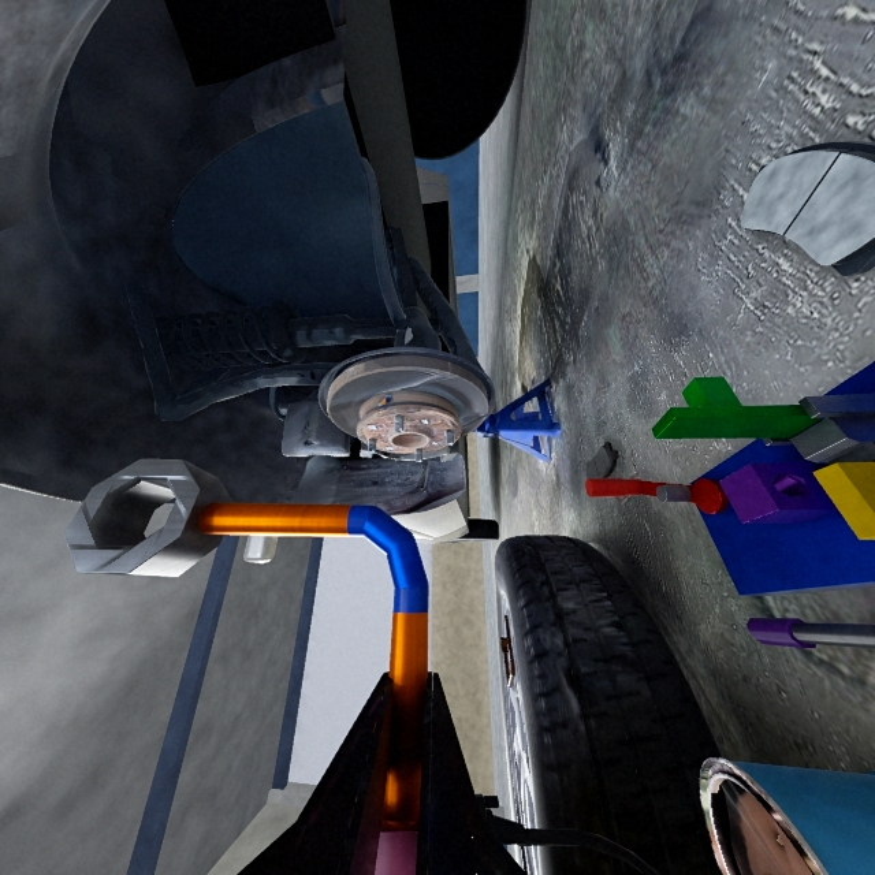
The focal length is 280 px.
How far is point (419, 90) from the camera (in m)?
1.024
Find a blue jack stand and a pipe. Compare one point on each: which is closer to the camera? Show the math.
Blue jack stand: pixel (512, 425), depth ≈ 81.7 cm
Pipe: pixel (189, 524), depth ≈ 6.7 cm
Depths: 6.7 < 81.7
Closer to the camera: pipe
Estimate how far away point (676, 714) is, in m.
0.271
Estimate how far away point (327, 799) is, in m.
0.035
